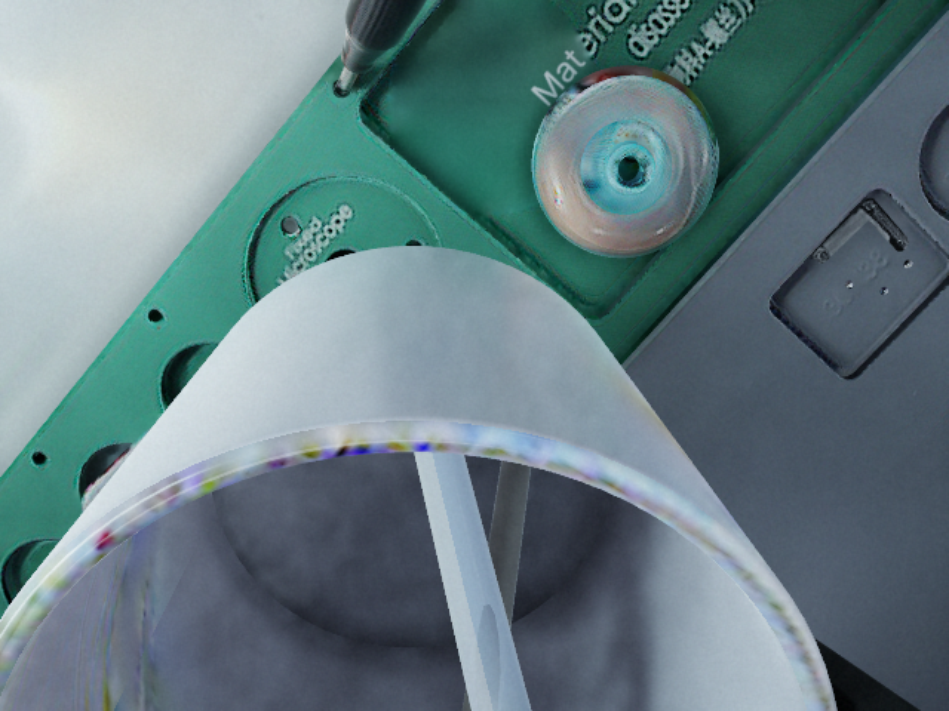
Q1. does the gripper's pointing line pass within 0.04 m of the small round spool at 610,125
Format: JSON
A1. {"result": false}

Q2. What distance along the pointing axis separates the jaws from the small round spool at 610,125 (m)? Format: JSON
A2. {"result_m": 0.122}

